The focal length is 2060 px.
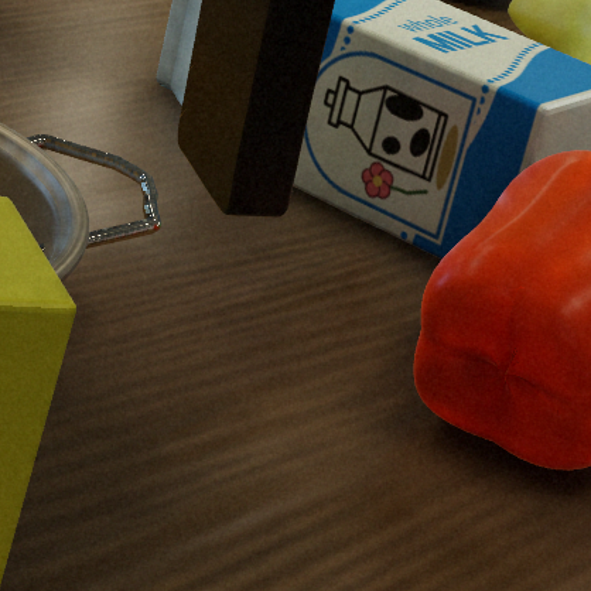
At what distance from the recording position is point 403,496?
32.9cm

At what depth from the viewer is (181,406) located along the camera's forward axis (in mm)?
340

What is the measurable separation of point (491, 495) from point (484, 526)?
0.011 metres

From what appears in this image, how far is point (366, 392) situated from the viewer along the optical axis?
360 mm

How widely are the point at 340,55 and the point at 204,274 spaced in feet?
0.205

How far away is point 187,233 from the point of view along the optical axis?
405mm

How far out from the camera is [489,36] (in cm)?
43.4

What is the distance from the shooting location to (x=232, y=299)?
1.254 feet

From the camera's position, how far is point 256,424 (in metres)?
0.340

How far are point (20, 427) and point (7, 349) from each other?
10 mm

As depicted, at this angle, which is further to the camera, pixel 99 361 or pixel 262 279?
pixel 262 279

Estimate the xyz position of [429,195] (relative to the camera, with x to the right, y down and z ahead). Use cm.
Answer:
(2.7, -2.0, 41.8)

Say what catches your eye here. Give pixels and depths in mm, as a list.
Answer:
- bell pepper (559, 352): 329 mm

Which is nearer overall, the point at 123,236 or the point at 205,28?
the point at 205,28

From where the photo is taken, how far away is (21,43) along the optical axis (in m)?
0.484

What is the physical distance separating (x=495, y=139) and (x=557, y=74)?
25mm

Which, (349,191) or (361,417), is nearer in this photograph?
(361,417)

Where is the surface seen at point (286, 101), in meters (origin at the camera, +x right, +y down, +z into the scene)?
(-0.001, -0.021, 0.222)
